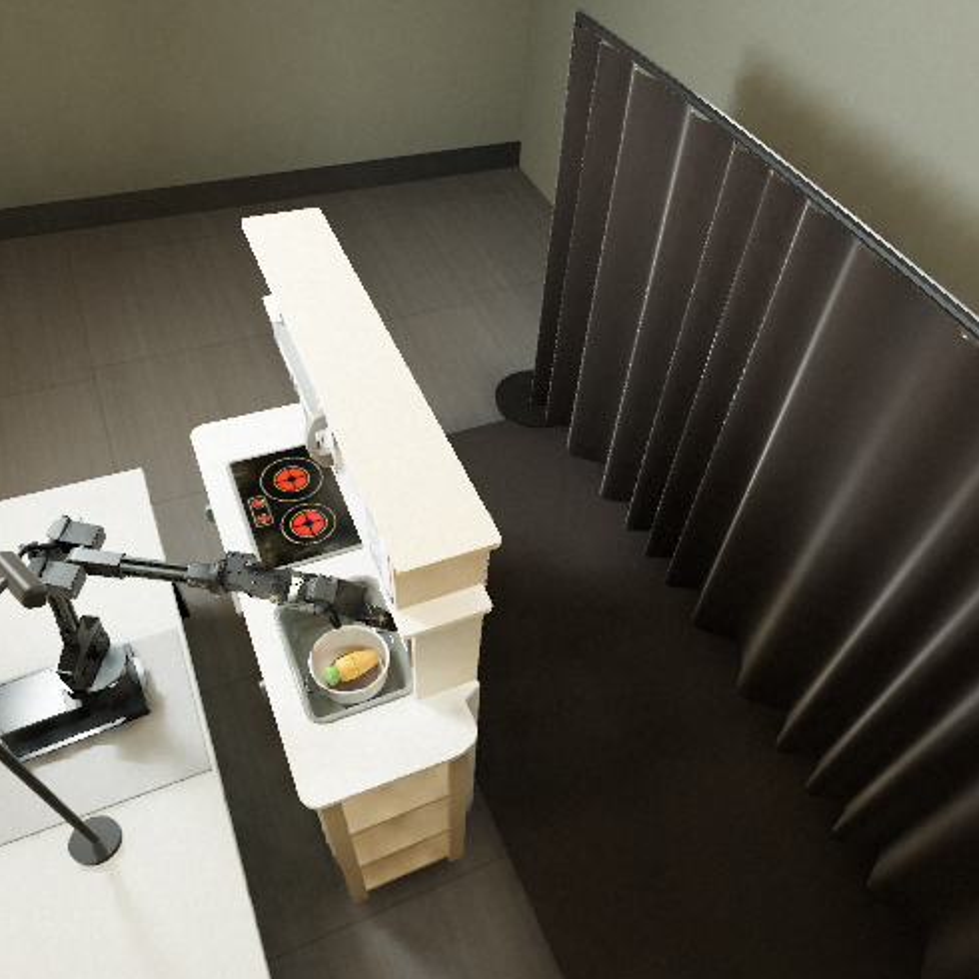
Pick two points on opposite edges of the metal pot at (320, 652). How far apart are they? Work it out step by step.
Real size ≈ 12.8 cm
Opposite edges: (340, 703), (356, 625)
Apparent size = sqrt((356 - 340)^2 + (703 - 625)^2) = 80 px
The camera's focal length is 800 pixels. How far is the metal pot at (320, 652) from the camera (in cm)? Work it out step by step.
Distance from the camera = focal length * real size / apparent size = 800 * 12.8 / 80 = 128.0 cm
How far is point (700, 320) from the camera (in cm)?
162.9
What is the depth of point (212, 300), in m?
2.611
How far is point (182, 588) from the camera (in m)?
1.938
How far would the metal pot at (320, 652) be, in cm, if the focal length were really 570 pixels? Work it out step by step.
Distance from the camera = focal length * real size / apparent size = 570 * 12.8 / 80 = 91.2 cm
